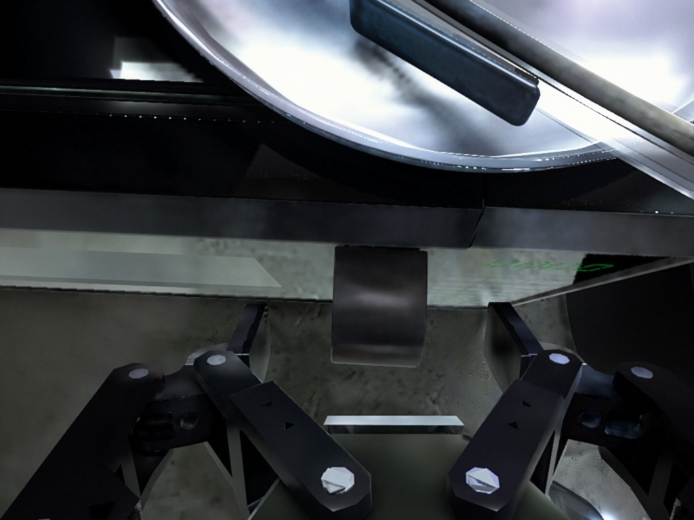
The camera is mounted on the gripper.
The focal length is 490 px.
Q1. which one closer to camera, the spot at pixel (x=316, y=153) or the spot at pixel (x=273, y=418)?
A1. In this photo, of the spot at pixel (x=316, y=153) and the spot at pixel (x=273, y=418), the one closer to the camera is the spot at pixel (x=273, y=418).

Q2. Tell me the distance from the camera to the spot at pixel (x=302, y=192). (in meters)
A2. The camera depth at the spot at pixel (x=302, y=192) is 0.134 meters.

Q3. Out of the spot at pixel (x=541, y=61) and the spot at pixel (x=29, y=103), which one is the farther away?
A3. Between the spot at pixel (x=541, y=61) and the spot at pixel (x=29, y=103), the more distant from the lens is the spot at pixel (x=29, y=103).

Q4. Answer this for the image: the spot at pixel (x=354, y=347) closer to the camera than the spot at pixel (x=444, y=61)?
A4. no

Q5. Report the point-to-point distance between the spot at pixel (x=354, y=347) and the spot at pixel (x=29, y=103). (in meters)
A5. In the real scene, the spot at pixel (x=354, y=347) and the spot at pixel (x=29, y=103) are separated by 0.120 meters, point to point.

Q6. Between the spot at pixel (x=444, y=61) and the spot at pixel (x=273, y=418), what's the distance in meters?
A6. The straight-line distance between the spot at pixel (x=444, y=61) and the spot at pixel (x=273, y=418) is 0.091 meters.

